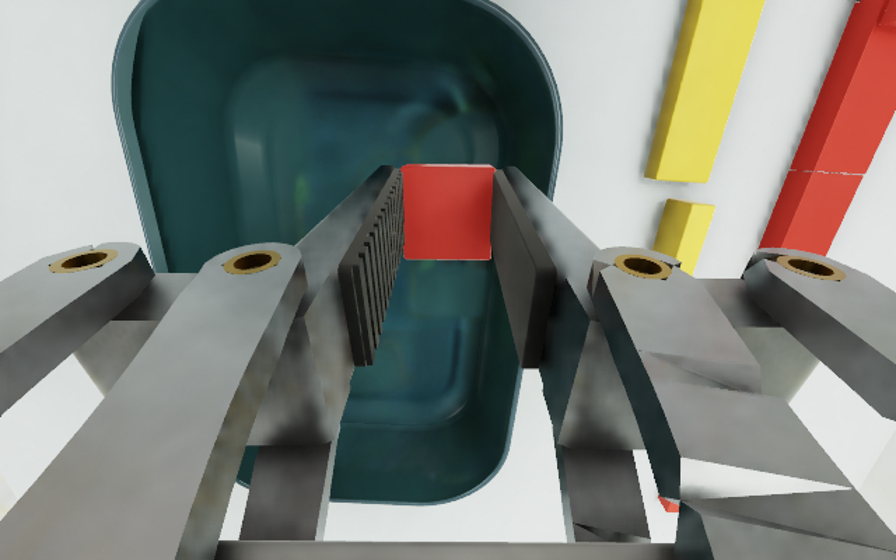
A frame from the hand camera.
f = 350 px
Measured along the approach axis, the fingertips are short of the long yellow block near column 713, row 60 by 8.2 centimeters.
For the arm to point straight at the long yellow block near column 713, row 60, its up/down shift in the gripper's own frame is 4.0 centimeters up.
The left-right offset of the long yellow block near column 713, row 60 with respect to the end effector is 12.1 centimeters to the right.
